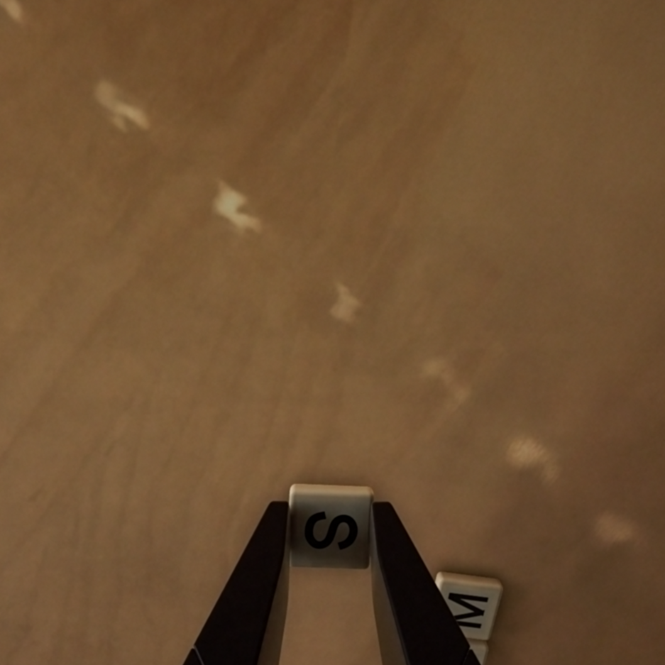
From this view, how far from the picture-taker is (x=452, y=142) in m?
0.127

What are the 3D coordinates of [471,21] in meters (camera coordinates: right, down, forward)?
(0.031, -0.070, 0.122)

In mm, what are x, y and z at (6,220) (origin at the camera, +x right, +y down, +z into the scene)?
(-80, -27, 130)

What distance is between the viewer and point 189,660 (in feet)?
0.263

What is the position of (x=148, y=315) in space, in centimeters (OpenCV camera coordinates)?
(-4.7, -0.4, 13.5)

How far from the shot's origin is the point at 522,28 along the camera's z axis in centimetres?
12.2

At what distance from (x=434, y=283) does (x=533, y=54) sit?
0.184ft

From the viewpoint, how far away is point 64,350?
0.448ft

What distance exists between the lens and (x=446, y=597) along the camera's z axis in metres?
0.150

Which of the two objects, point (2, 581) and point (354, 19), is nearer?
point (354, 19)

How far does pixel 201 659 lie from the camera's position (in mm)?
80

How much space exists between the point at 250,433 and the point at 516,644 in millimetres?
104

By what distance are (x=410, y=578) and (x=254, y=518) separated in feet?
0.214

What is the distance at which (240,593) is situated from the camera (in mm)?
91

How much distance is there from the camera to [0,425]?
141mm

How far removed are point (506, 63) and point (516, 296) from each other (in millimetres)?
54

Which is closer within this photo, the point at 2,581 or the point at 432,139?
the point at 432,139

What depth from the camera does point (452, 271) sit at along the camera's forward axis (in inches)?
5.27

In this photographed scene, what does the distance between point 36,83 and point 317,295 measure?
0.266ft
